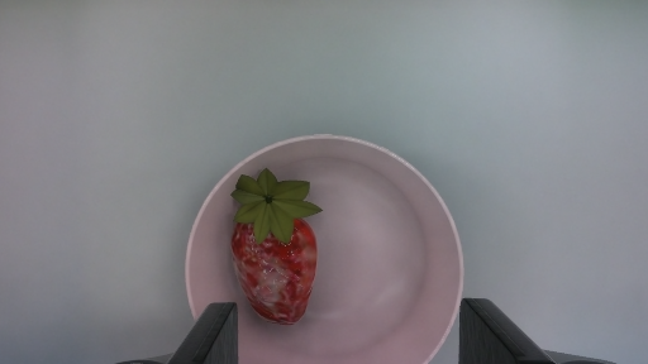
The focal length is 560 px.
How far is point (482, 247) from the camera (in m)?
0.285
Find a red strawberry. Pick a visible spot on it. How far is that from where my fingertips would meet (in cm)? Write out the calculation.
Where the fingertips would meet: pixel (348, 343), depth: about 12.3 cm
Red strawberry: pixel (281, 291), depth: about 25.8 cm
Forward = object depth - fingertip depth = 25.8 - 12.3 = 13.5 cm
Right of the fingertips: about -2.5 cm
Down from the fingertips: about 1.5 cm
Straight-line distance = sqrt(forward^2 + right^2 + down^2) = sqrt(13.5^2 + (-2.5)^2 + 1.5^2) = 13.8 cm
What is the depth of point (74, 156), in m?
0.285
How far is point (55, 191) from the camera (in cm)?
28.7
